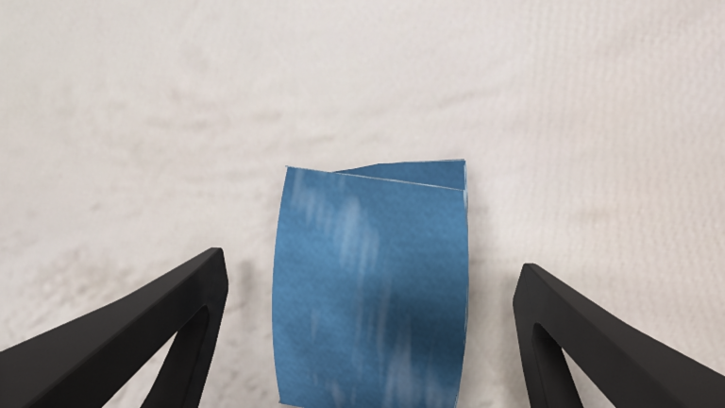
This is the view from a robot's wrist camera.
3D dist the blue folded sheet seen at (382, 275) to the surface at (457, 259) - 2 cm
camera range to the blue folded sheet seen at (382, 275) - 12 cm
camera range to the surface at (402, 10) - 13 cm
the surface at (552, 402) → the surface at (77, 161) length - 14 cm
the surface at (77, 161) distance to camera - 13 cm
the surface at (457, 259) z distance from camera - 12 cm
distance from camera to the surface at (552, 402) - 10 cm
